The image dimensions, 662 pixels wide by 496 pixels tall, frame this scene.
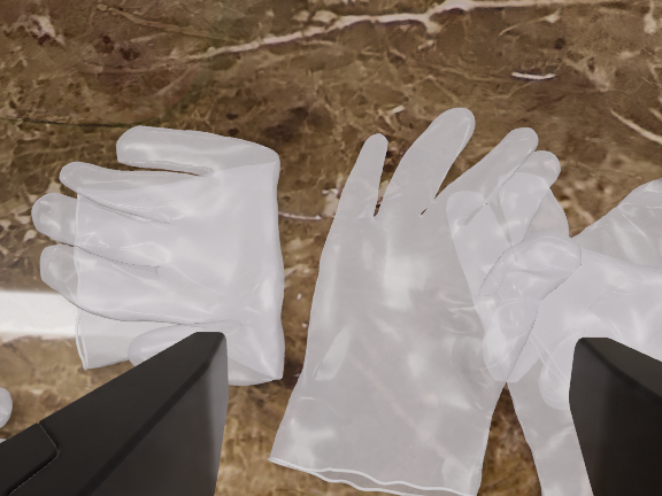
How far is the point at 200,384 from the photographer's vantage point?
91 mm

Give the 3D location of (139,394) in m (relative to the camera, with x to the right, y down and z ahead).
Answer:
(-0.020, 0.015, 0.083)

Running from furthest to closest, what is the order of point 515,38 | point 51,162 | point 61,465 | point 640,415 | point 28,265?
point 515,38, point 51,162, point 28,265, point 640,415, point 61,465

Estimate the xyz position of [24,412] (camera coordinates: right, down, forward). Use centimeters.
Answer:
(-14.9, 8.0, 39.7)

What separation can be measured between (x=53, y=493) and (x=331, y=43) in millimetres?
466

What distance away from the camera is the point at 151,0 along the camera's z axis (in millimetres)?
520

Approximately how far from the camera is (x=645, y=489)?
0.087 meters

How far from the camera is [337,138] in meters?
0.471

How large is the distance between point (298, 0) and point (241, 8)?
0.119 ft

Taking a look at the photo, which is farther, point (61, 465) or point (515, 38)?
point (515, 38)

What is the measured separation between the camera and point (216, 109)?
0.480 m

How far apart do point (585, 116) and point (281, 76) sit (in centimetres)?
18.3

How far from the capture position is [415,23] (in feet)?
1.675

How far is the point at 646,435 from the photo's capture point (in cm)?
8.6

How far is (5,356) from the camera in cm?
41.1

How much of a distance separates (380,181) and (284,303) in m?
0.091
